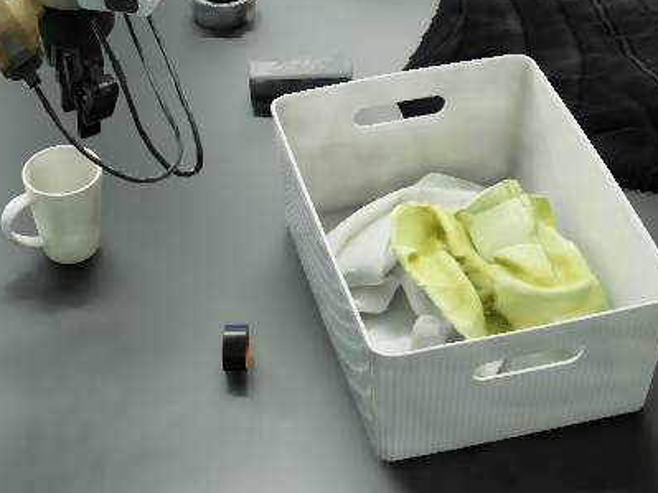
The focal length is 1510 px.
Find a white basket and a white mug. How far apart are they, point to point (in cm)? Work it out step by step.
White basket: pixel (353, 169), depth ≈ 163.9 cm
White mug: pixel (60, 223), depth ≈ 157.0 cm
Difference across the image ≈ 31.7 cm
Depth difference = 163.9 - 157.0 = 6.9 cm
Distance = √(difference across the image² + depth difference²) = √(31.7² + 6.9²) = 32.4 cm
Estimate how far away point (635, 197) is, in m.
1.670
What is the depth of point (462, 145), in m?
1.653
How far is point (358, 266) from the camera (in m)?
1.516
